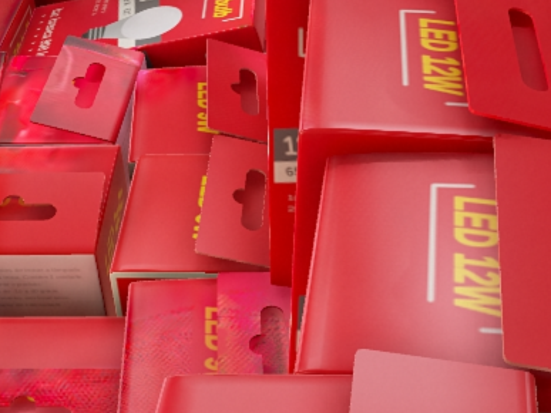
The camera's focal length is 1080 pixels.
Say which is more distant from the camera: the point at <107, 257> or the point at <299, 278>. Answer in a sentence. I think the point at <107, 257>.
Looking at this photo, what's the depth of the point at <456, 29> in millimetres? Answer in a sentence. The camera is 239 millimetres from the point at <456, 29>.
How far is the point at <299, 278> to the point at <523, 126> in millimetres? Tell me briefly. Around 58 millimetres.
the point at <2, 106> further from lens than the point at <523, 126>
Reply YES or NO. YES
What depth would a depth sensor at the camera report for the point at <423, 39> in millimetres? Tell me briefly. 235 millimetres or so.
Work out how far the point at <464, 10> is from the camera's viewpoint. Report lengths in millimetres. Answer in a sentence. It's 234 millimetres away.
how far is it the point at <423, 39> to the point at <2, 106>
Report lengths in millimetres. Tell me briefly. Just about 218 millimetres.
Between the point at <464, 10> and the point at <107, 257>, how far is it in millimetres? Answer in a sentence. The distance is about 165 millimetres.
